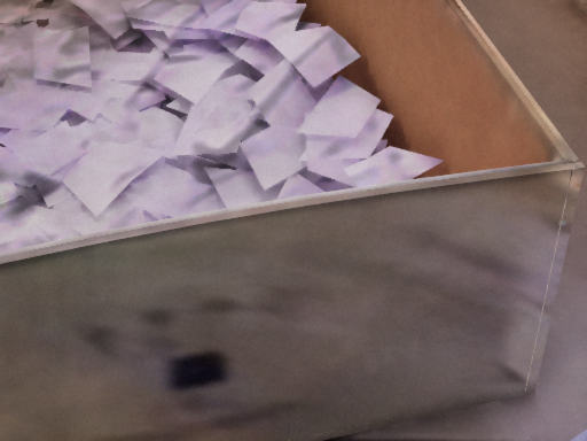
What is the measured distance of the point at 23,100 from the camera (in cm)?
35.1

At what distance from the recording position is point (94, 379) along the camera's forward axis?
247 millimetres

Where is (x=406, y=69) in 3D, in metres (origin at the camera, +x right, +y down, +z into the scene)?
(0.031, -0.041, 0.323)

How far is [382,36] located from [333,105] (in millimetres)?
24

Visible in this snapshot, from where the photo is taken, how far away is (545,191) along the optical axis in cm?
25.0

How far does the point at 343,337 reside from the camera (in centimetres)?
26.3

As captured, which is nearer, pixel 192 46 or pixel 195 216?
pixel 195 216

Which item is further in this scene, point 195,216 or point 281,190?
point 281,190

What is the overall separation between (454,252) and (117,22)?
0.552 ft

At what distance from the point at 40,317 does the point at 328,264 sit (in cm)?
6.0

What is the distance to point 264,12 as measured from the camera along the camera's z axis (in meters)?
0.365

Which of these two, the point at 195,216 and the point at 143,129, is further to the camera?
the point at 143,129

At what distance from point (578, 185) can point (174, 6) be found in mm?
176

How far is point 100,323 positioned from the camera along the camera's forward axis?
236 millimetres

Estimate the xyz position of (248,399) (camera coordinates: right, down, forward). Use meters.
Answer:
(-0.010, 0.041, 0.268)

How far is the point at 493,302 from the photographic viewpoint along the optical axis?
0.271 metres

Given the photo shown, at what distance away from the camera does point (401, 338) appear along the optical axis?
27.0 cm
